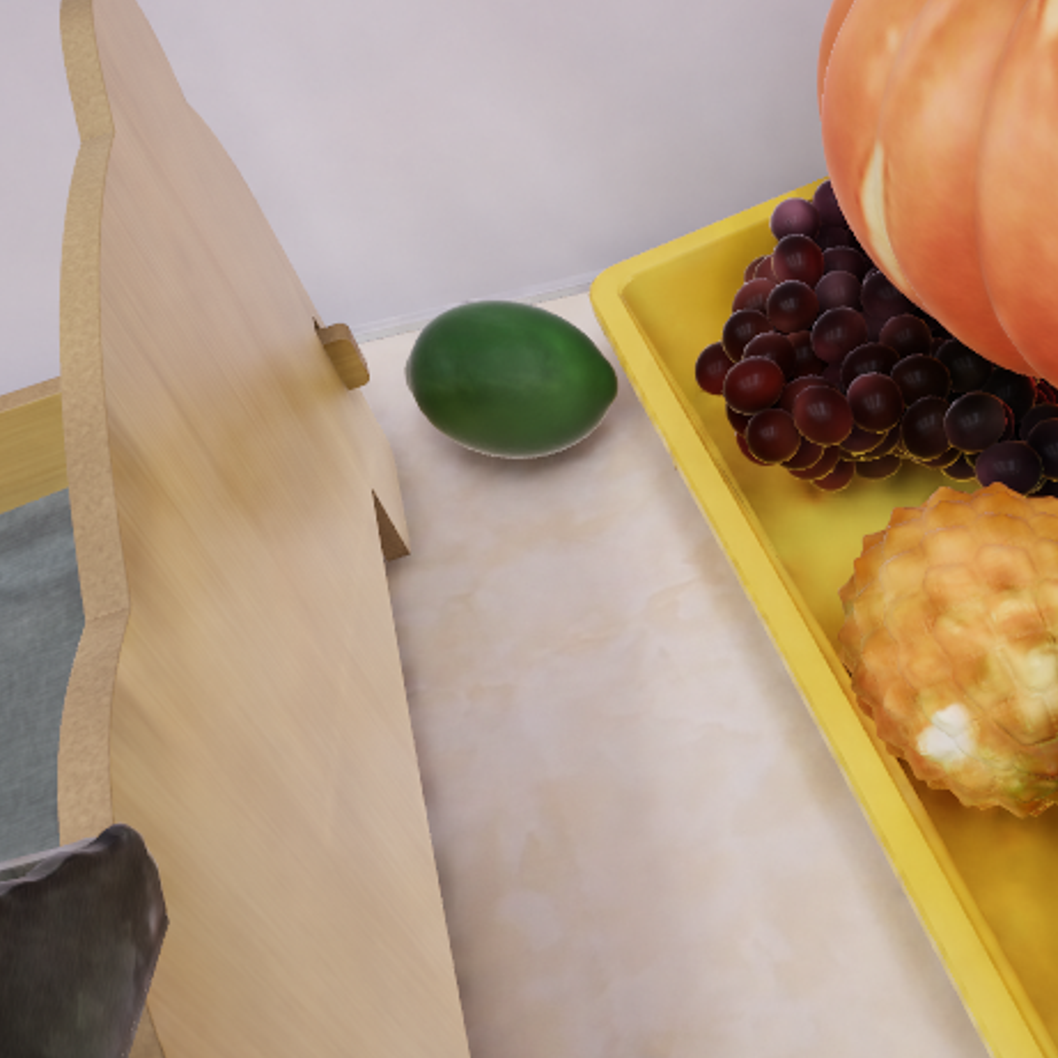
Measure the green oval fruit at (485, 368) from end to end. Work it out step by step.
True size ≈ 7.9 cm
Opposite edges: (419, 335), (598, 425)
Apparent size = √((598 - 419)² + (425 - 335)²) = 200 px
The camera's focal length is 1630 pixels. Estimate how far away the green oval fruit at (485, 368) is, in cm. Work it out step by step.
Distance = focal length × true size / apparent size = 1630 × 7.9 / 200 = 64.4 cm
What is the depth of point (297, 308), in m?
0.588
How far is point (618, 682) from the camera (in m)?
0.589
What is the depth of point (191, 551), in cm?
36.6
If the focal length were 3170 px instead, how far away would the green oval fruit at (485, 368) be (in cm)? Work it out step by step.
Distance = focal length × true size / apparent size = 3170 × 7.9 / 200 = 125.2 cm
